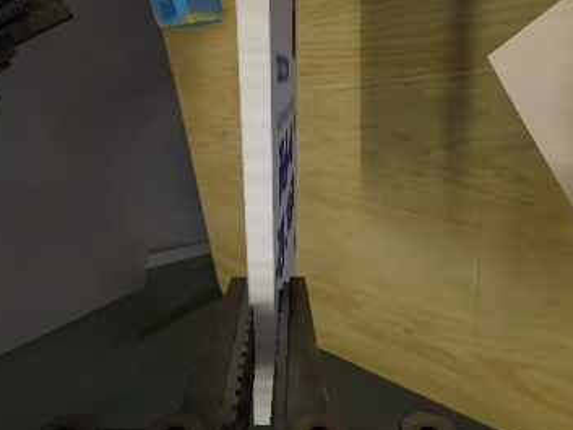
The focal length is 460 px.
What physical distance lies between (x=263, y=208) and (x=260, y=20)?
0.146 ft

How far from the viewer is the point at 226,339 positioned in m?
0.114

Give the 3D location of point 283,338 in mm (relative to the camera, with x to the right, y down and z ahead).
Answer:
(-1, 31, 115)

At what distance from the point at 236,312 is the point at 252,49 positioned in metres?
0.067

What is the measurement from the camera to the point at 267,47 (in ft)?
0.360

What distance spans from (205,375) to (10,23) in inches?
12.14

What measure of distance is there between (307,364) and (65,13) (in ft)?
1.263

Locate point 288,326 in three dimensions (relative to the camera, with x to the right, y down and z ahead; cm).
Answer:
(0.0, 2.9, 11.9)

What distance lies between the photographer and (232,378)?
0.103 metres

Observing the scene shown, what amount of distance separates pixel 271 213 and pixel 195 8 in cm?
35.7

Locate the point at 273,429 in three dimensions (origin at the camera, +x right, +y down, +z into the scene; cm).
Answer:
(-0.3, 4.4, 9.4)

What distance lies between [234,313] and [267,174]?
0.126 ft

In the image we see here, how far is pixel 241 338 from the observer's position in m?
0.116

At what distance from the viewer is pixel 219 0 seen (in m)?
0.436

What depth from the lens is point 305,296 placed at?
5.15 inches

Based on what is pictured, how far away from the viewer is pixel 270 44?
0.110 metres

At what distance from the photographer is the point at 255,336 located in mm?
133

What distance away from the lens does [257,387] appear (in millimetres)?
138
